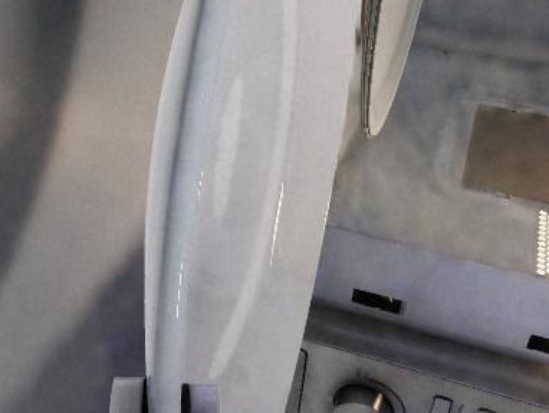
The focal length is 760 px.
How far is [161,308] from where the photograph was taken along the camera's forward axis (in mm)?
93

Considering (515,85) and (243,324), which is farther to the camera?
(515,85)

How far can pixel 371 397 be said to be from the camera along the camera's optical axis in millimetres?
405

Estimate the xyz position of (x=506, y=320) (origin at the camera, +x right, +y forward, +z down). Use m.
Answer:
(0.116, 0.395, 0.057)

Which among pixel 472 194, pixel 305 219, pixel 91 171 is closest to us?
pixel 91 171

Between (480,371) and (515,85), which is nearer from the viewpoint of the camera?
(480,371)

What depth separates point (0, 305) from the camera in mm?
193

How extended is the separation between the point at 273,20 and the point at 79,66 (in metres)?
0.056

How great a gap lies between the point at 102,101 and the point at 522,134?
33.4cm

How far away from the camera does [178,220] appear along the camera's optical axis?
90 millimetres

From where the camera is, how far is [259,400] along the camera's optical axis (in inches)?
8.73

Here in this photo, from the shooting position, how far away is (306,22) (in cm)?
23.0

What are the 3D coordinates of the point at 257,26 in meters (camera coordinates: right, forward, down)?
(-0.004, 0.175, -0.041)

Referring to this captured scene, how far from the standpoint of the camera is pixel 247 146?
0.192 m

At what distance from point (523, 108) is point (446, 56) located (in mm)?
89

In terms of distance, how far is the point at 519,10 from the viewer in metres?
0.580
